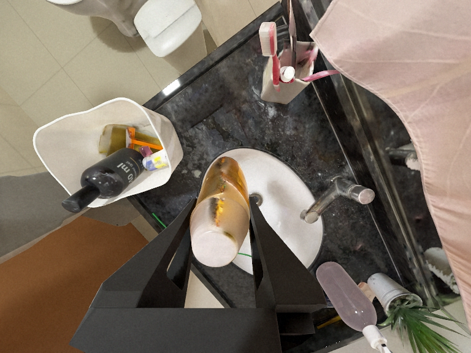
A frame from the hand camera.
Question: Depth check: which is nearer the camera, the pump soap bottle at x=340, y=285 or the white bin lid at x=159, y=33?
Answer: the pump soap bottle

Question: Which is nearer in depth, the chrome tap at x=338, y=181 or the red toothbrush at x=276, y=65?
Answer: the red toothbrush

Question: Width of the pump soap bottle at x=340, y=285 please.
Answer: 2.8 in

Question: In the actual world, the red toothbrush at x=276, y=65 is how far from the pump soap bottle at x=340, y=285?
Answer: 18.2 in

